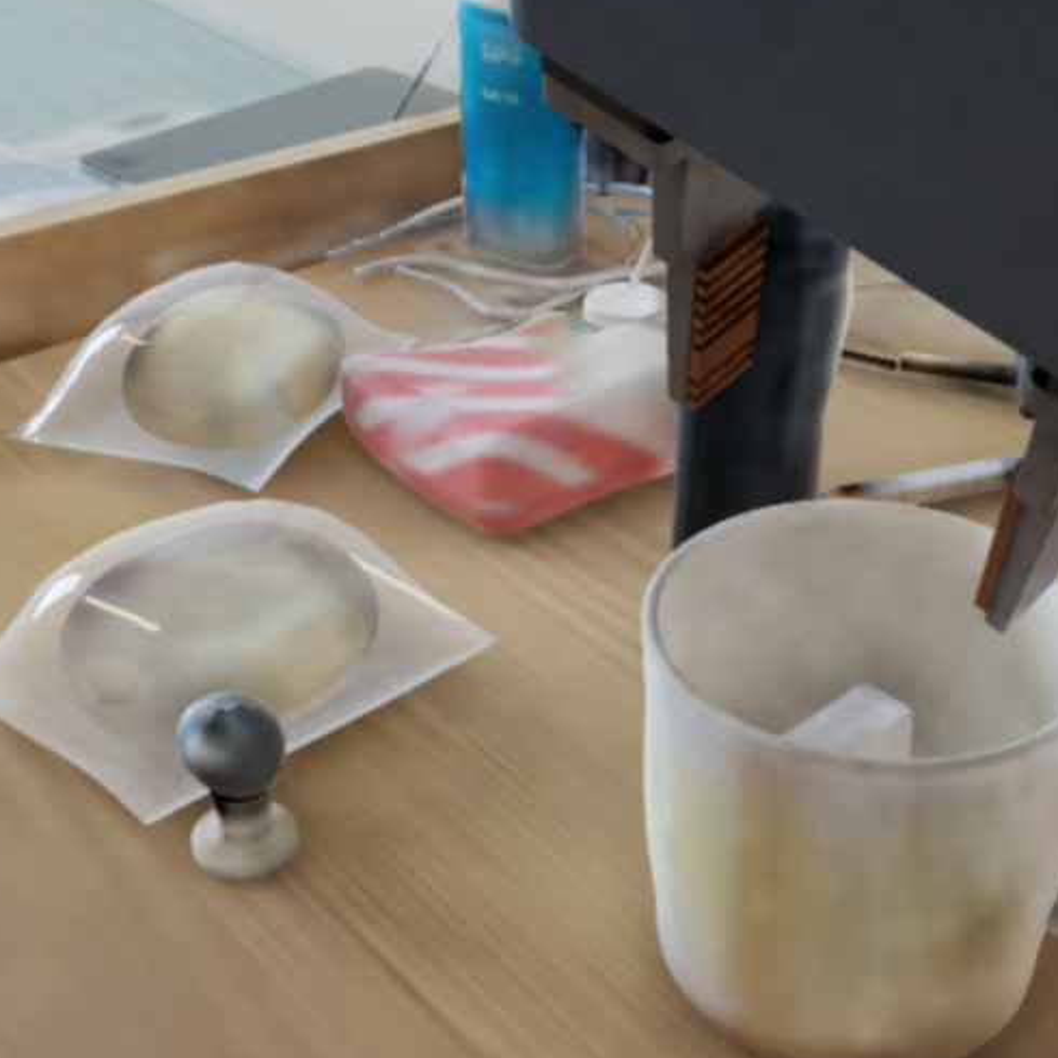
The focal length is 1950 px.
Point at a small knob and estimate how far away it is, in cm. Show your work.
Location: (253, 739)
Opposite edges: (224, 691), (250, 876)
Size in the image = √((250 − 224)² + (876 − 691)²) = 187 px
Physical size ≈ 4.1 cm
Distance from the camera = focal length × physical size ÷ size in the image = 1950 × 4.1 ÷ 187 = 42.8 cm
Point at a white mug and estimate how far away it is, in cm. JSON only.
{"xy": [888, 877], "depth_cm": 34.3}
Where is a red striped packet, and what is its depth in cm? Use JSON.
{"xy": [517, 443], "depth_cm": 53.9}
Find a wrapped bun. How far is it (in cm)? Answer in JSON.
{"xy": [111, 627], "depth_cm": 44.7}
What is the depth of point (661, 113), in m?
0.289
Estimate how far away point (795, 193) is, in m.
0.277
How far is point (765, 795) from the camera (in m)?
0.342
